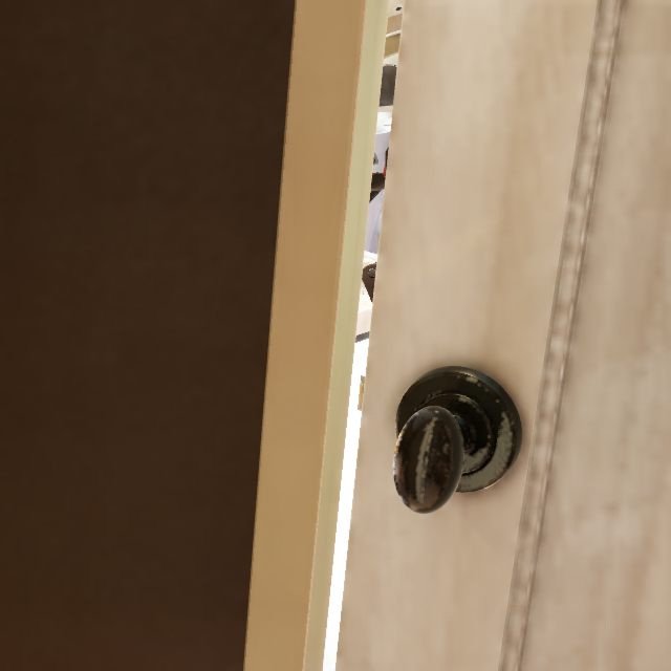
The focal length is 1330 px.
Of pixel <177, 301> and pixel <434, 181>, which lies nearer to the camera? Pixel <177, 301>.
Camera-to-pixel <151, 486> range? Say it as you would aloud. Three hundred sixty-eight millimetres.
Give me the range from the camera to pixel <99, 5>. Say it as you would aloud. Three hundred twenty-six millimetres.
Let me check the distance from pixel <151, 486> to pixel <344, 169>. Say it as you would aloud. One hundred four millimetres.
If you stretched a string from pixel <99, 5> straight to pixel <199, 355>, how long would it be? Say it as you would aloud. Ninety-four millimetres.
